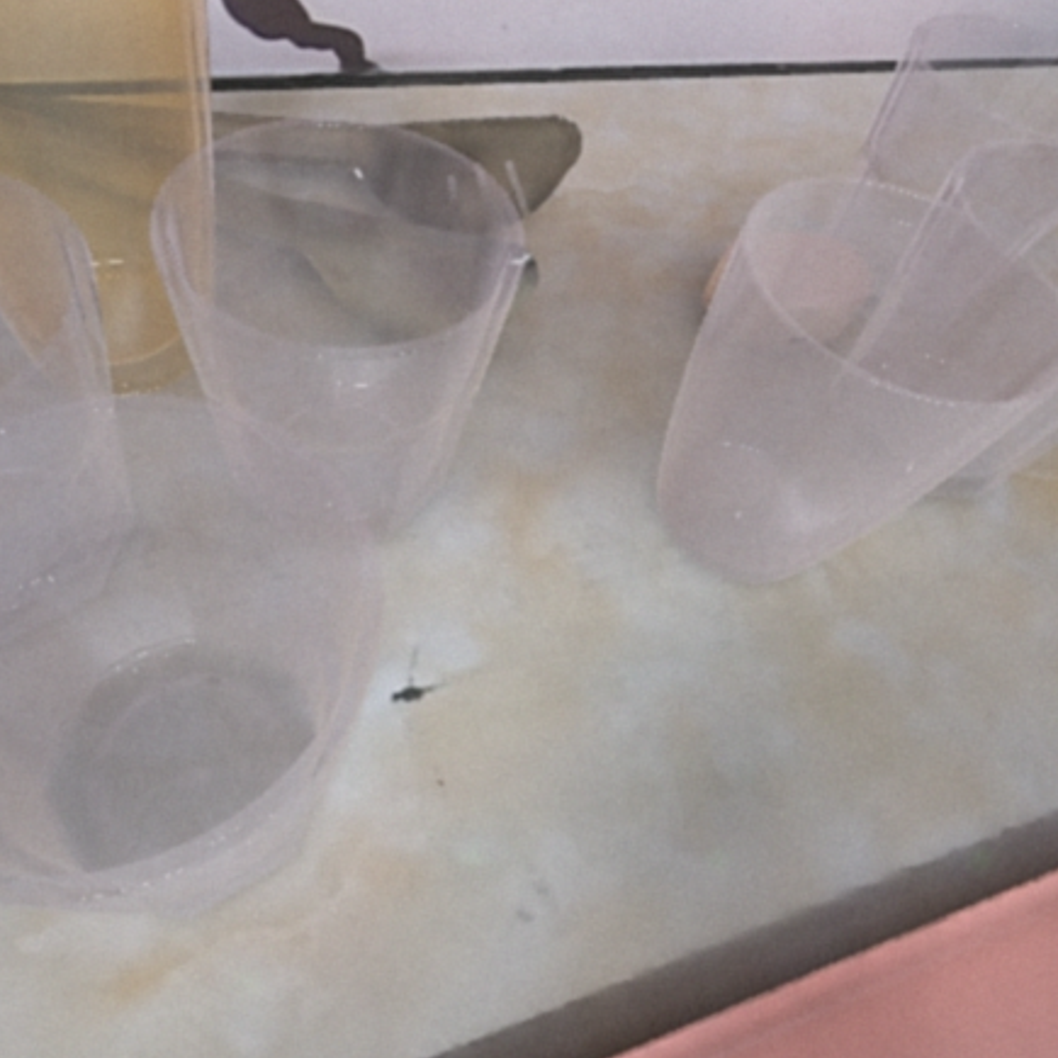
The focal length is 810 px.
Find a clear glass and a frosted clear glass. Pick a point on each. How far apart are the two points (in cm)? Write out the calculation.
Clear glass: pixel (69, 689), depth: about 18.8 cm
Frosted clear glass: pixel (777, 458), depth: about 19.3 cm
Difference in the image plane: about 17.4 cm
Depth difference = 19.3 - 18.8 = 0.5 cm
Total distance = sqrt(difference in the image plane^2 + depth difference^2) = sqrt(17.4^2 + 0.5^2) = 17.4 cm
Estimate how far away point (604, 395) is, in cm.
28.8
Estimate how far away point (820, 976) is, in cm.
17.5
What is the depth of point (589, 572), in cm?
24.5
